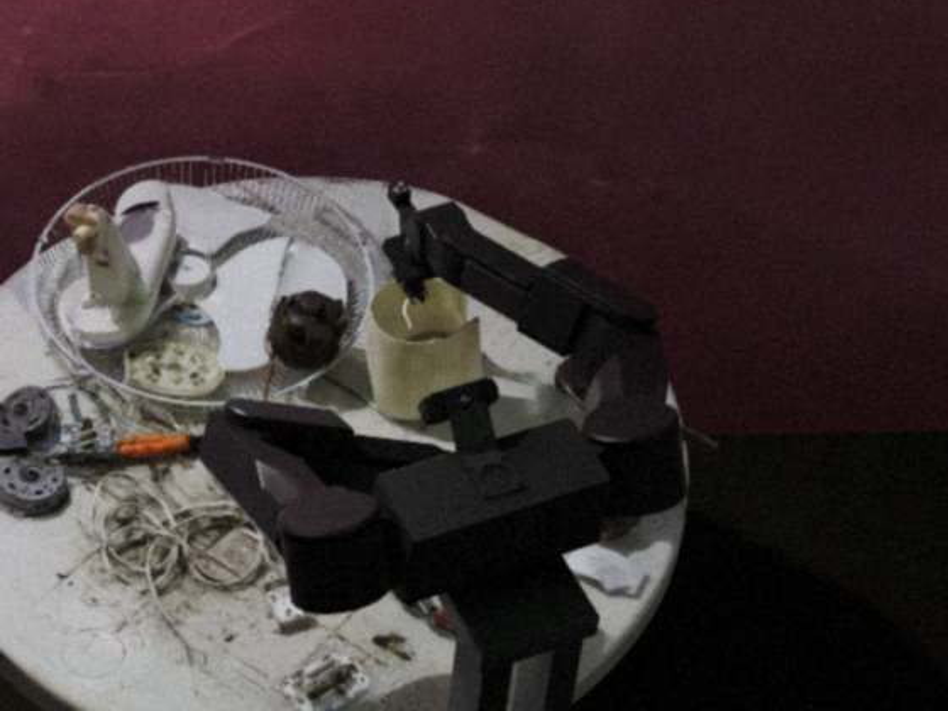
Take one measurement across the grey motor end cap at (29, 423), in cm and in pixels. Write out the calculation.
Physical size ≈ 9.3 cm
Endpoints: (29, 385), (29, 449)
Size in the image = 449 - 385 = 64 px
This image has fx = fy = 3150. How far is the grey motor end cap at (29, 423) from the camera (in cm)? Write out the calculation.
Distance from the camera = focal length × physical size / size in the image = 3150 × 9.3 / 64 = 457.7 cm
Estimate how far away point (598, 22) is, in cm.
490.2
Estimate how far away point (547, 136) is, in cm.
506.1
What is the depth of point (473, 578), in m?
3.745
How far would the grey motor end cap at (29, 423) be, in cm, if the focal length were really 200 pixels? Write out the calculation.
Distance from the camera = focal length × physical size / size in the image = 200 × 9.3 / 64 = 29.1 cm
